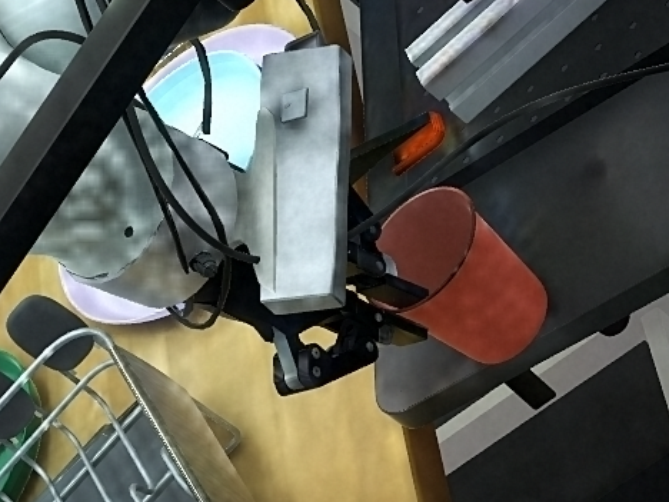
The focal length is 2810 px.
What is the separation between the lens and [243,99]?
197.7cm

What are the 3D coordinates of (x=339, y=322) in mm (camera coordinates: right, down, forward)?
(3, 38, 1508)

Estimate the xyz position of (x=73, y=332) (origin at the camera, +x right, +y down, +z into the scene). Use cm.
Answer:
(-16.4, 5.1, 176.8)

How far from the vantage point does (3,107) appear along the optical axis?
1290 mm

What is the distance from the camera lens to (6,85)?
1.296 meters

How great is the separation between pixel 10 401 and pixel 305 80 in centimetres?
50.2

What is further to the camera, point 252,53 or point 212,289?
point 252,53

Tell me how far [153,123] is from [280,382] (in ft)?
0.556

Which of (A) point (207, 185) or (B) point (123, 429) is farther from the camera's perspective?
(B) point (123, 429)

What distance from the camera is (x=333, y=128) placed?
4.498 feet

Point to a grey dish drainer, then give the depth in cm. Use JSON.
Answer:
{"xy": [150, 476], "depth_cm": 180.4}

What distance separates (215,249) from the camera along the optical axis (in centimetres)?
138.1

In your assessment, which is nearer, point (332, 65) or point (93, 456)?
point (332, 65)

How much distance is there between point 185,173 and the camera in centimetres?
132.3

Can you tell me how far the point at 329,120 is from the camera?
1373 millimetres

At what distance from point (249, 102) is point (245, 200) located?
1.925 ft

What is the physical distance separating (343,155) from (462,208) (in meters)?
0.209

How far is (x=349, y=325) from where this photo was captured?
4.924 feet
